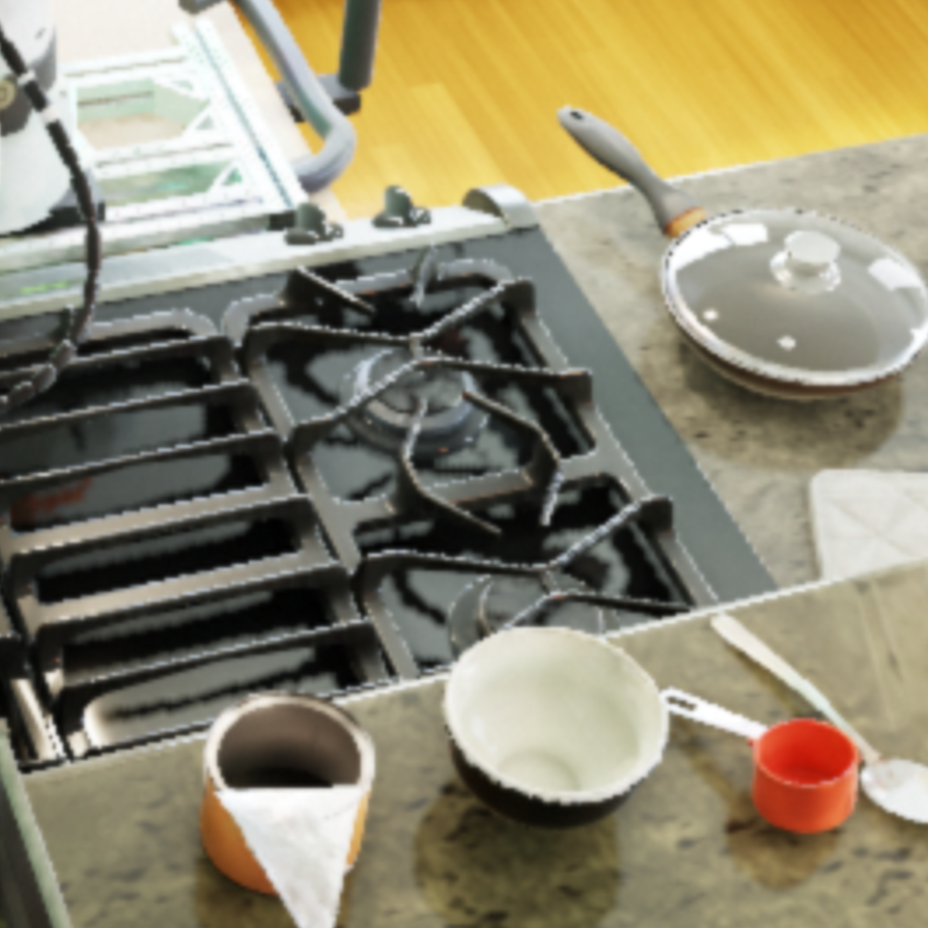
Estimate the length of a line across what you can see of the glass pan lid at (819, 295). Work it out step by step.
True span ≈ 19.1 cm
Endpoints: (668, 295), (927, 295)
Span in the image = 927 − 668 = 259 px
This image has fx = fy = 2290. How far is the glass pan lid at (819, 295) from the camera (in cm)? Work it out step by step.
Depth = focal length × true span ÷ span in the image = 2290 × 19.1 ÷ 259 = 168.9 cm
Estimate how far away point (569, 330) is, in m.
1.70
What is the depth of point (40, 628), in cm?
140.7
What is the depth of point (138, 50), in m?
2.08
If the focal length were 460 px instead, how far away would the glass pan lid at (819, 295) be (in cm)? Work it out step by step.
Depth = focal length × true span ÷ span in the image = 460 × 19.1 ÷ 259 = 33.9 cm
